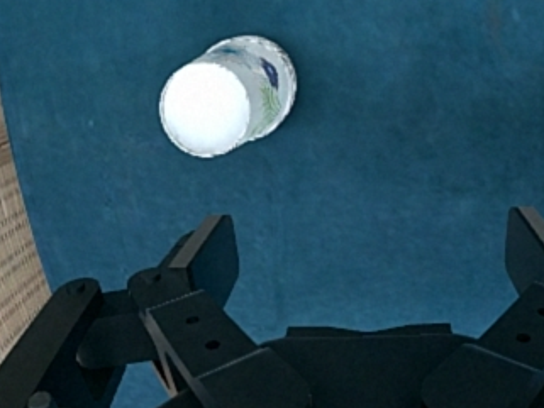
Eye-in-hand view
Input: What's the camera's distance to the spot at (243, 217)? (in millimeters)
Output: Looks like 390 millimeters.
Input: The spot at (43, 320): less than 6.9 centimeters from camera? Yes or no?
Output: No.
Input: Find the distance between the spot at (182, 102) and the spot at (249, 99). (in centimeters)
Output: That's roughly 4.0 centimeters.
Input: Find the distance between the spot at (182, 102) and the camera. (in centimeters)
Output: Roughly 26.3 centimeters.
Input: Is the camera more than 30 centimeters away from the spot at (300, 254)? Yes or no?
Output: Yes.
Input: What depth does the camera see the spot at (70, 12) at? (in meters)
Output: Somewhere near 0.355 meters.
